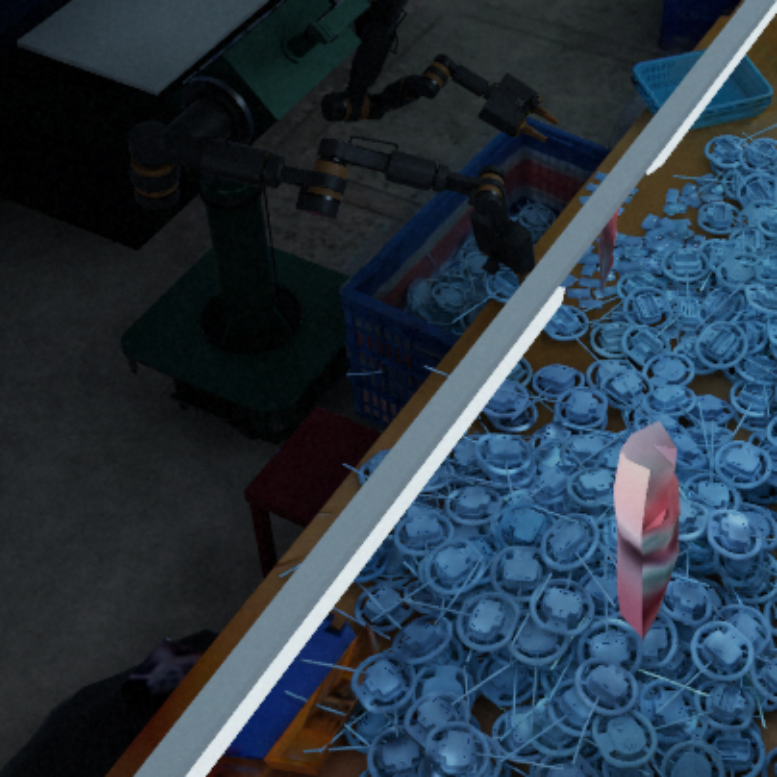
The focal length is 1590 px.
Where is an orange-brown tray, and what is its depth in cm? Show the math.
Location: (291, 745)
Edges: (300, 711), (340, 741)
Apparent size = √((340 - 300)² + (741 - 711)²) = 50 px
Physical size ≈ 8.1 cm
Distance from the camera = focal length · physical size / apparent size = 1590 · 8.1 / 50 = 257.6 cm
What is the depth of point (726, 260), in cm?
324.2
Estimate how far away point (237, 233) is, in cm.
370.2
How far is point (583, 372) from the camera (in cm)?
316.2
